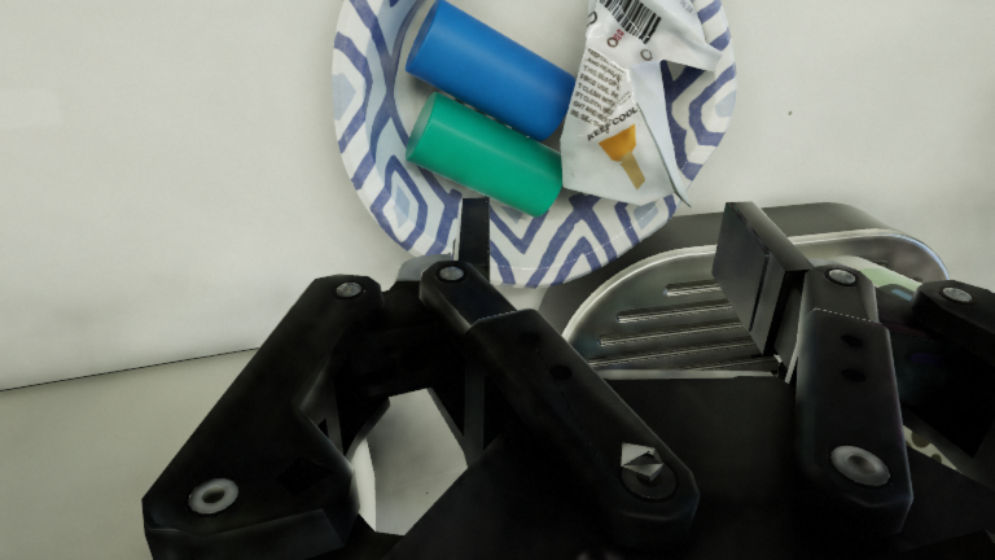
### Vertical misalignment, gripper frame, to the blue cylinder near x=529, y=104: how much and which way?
0.3 inches up

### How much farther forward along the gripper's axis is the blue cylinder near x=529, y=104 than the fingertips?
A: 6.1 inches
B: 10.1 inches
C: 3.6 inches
C: 3.6 inches

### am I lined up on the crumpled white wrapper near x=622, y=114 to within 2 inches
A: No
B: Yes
B: Yes

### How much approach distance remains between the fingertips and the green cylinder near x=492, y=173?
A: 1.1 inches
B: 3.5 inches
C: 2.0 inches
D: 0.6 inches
B: 3.5 inches

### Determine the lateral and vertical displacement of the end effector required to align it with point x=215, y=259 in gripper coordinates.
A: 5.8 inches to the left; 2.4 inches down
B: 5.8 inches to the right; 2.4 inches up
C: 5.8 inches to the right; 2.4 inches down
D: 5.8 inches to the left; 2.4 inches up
A: 5.8 inches to the left; 2.4 inches down

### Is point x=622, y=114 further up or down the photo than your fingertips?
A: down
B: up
B: up

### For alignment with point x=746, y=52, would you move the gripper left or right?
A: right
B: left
A: right

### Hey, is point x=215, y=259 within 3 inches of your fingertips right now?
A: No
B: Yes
A: No

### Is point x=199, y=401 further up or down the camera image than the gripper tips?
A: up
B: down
B: down

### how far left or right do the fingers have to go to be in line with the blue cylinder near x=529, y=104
0.5 inches to the left

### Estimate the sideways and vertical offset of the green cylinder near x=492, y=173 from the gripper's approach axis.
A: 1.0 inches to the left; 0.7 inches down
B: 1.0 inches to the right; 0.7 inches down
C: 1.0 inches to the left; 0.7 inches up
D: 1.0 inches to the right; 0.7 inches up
A: 1.0 inches to the left; 0.7 inches down

